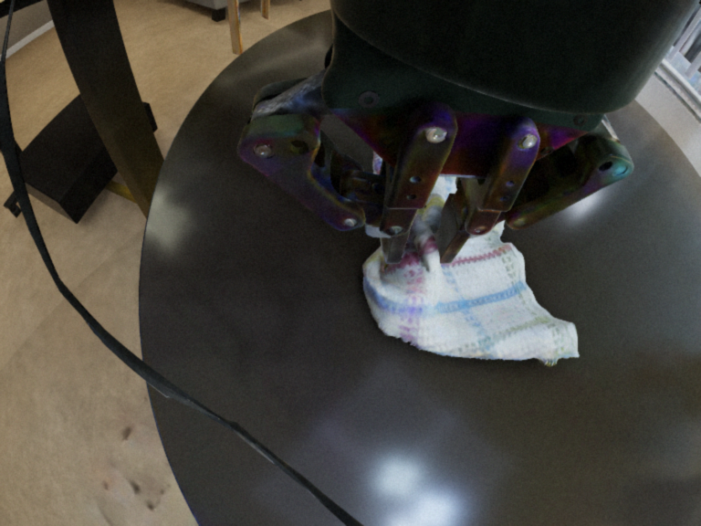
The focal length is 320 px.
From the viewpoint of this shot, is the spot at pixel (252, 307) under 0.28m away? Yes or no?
yes
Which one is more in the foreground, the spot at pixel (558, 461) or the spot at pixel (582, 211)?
the spot at pixel (558, 461)
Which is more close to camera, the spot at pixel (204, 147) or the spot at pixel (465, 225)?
the spot at pixel (465, 225)
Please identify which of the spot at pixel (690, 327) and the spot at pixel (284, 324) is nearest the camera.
the spot at pixel (284, 324)
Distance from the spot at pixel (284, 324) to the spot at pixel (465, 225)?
0.107m
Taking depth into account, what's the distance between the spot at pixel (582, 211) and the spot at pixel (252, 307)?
0.300m
